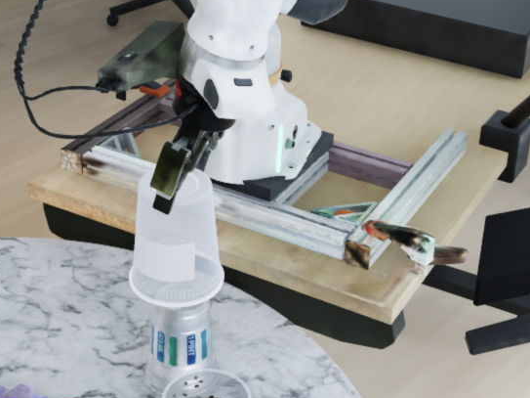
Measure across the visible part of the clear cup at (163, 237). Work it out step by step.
Real size ≈ 9.6 cm
Edge pixels: (134, 237), (216, 237)
Apparent size = 216 - 134 = 82 px
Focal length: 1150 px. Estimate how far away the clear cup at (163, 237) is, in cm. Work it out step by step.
Distance from the camera = focal length * real size / apparent size = 1150 * 9.6 / 82 = 134.6 cm
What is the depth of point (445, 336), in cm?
277.4
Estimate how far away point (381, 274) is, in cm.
160.5
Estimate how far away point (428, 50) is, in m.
2.26
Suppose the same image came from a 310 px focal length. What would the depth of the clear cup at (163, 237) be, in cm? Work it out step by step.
Distance from the camera = focal length * real size / apparent size = 310 * 9.6 / 82 = 36.3 cm
